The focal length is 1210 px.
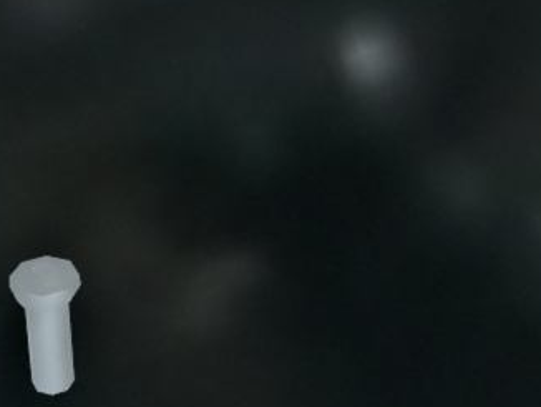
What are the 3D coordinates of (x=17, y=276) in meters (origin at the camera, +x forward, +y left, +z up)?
(0.102, 0.022, -0.006)

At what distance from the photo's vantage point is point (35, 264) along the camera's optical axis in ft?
0.338

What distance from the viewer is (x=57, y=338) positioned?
0.343 feet

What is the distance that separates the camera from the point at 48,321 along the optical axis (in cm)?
10.3

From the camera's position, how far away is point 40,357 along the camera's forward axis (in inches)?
4.16

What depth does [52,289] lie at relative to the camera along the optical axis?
0.332 feet

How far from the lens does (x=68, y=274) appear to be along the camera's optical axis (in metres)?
0.103

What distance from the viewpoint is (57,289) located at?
101 millimetres

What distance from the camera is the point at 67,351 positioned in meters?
0.106

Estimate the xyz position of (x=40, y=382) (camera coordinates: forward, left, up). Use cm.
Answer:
(10.7, 2.1, -1.6)
